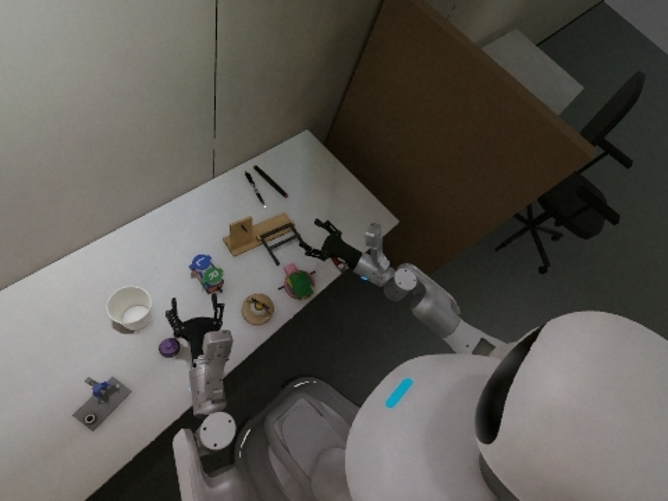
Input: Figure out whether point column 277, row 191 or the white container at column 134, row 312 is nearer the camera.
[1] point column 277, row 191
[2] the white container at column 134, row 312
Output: 2
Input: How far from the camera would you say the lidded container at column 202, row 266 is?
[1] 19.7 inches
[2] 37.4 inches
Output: 2
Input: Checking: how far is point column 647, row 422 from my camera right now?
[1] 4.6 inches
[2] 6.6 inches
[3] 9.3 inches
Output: 3
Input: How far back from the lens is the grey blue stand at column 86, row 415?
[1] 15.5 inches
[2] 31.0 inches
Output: 2
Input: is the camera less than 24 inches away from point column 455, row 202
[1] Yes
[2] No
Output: 2
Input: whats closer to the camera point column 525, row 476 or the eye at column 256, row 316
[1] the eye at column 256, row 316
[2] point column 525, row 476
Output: 2
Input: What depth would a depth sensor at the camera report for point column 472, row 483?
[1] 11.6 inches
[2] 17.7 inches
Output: 2
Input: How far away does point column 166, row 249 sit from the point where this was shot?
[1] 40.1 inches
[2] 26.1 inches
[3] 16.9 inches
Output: 1
